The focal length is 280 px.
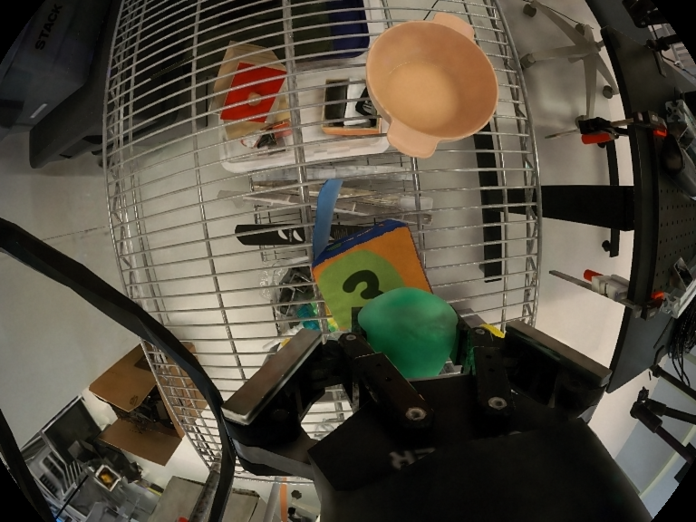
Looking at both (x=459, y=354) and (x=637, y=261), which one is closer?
(x=459, y=354)

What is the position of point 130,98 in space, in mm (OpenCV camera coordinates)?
(-282, -211, 234)

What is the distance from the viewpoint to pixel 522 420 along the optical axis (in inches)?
2.46

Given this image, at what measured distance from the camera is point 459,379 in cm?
9.0

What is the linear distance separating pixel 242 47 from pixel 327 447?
568mm

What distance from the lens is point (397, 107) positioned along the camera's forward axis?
9.29 inches

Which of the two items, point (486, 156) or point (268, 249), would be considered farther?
point (486, 156)

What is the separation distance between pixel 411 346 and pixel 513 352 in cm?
5.0

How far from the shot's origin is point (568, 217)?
471 mm

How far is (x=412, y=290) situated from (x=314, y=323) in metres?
0.567

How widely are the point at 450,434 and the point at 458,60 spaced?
0.980 feet

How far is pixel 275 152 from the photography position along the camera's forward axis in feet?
2.088

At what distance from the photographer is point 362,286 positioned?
197 mm

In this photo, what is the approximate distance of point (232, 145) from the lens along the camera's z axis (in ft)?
2.107

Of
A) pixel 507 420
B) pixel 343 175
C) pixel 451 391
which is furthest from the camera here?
pixel 343 175

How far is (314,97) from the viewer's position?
61.7 centimetres

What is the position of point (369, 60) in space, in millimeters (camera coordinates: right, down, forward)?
(17, -164, 184)
